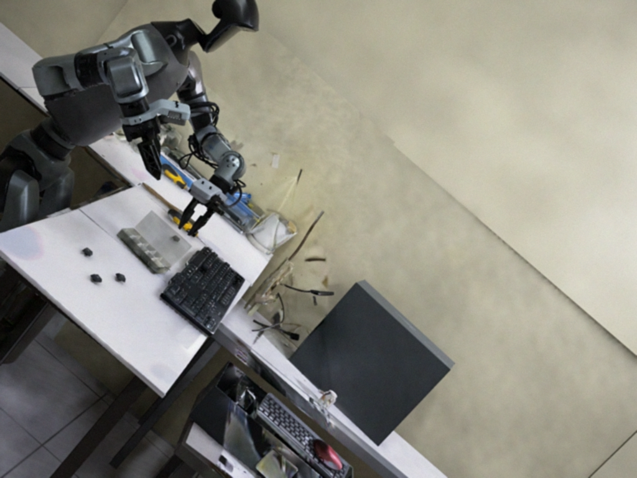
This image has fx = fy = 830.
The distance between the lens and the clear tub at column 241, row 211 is 2.44 metres.
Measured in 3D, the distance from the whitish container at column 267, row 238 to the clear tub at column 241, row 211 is 0.11 metres.
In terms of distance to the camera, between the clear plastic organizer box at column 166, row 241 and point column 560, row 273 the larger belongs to point column 560, row 273.
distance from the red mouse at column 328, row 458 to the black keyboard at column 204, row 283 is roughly 0.60 metres
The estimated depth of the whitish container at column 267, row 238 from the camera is 2.45 metres.
